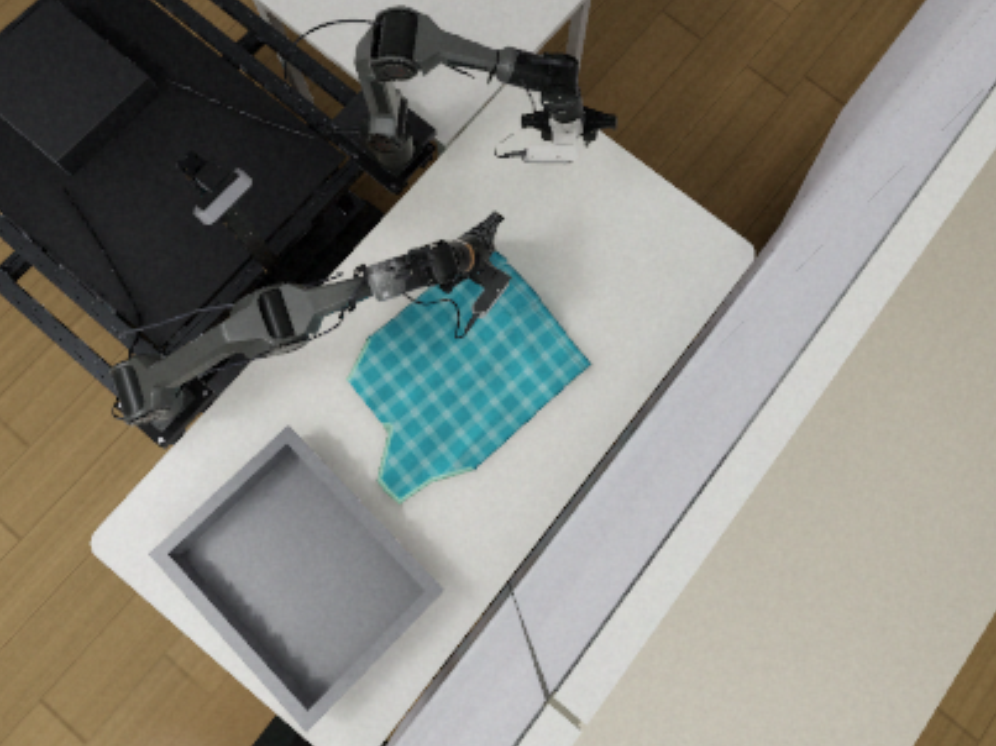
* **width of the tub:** 0.38 m
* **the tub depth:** 1.66 m
